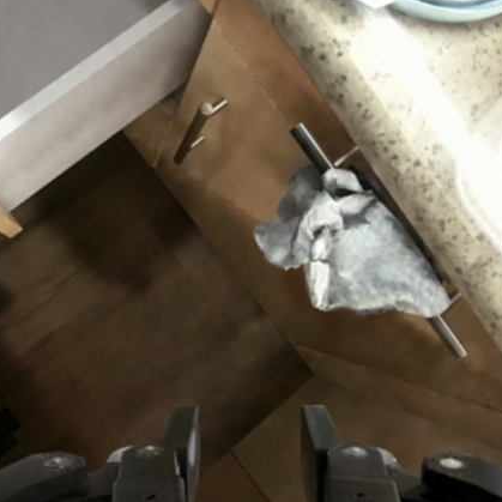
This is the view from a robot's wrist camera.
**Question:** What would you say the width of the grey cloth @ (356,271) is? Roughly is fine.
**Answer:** Close to 9 cm.

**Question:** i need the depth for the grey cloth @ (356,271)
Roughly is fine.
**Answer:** Roughly 39 cm.

